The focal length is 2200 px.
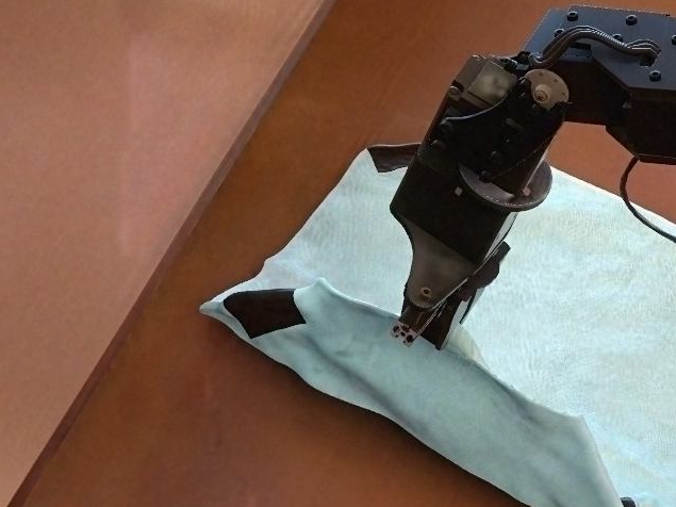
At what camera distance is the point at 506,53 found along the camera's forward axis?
1237 millimetres

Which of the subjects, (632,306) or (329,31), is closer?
(632,306)

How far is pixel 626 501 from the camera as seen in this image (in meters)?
1.010

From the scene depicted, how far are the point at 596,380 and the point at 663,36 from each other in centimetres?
31.8

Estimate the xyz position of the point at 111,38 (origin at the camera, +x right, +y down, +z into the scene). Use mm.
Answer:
(-110, -104, 1065)

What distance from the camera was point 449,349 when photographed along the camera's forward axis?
0.973 metres

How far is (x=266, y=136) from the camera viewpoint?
1195mm

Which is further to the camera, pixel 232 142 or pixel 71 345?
pixel 232 142

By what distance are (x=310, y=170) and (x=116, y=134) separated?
177 millimetres

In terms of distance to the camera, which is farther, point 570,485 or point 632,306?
point 632,306

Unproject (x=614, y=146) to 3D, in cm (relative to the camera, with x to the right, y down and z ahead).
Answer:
(15.1, -5.8, 119.8)

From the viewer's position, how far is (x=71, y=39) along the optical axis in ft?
3.491

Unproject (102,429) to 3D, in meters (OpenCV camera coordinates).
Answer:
(-0.115, 0.086, 1.079)

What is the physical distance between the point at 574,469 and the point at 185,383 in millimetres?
216

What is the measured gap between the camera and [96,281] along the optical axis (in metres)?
0.977

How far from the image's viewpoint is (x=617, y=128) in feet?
2.732

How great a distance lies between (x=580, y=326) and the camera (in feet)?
3.680

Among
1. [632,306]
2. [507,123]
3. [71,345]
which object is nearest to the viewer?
[507,123]

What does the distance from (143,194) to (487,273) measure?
0.175 metres

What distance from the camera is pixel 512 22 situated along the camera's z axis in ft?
4.108

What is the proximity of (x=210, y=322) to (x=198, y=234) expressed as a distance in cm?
5.7

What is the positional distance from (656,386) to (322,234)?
190 millimetres

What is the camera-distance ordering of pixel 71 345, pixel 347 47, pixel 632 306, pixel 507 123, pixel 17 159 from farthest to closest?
pixel 347 47
pixel 632 306
pixel 17 159
pixel 71 345
pixel 507 123
